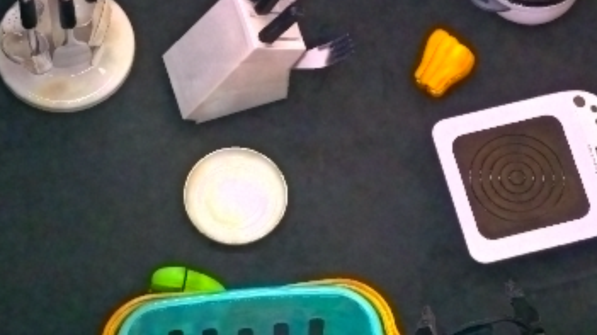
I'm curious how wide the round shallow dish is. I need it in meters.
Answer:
0.10
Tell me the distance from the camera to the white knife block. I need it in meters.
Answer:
2.40
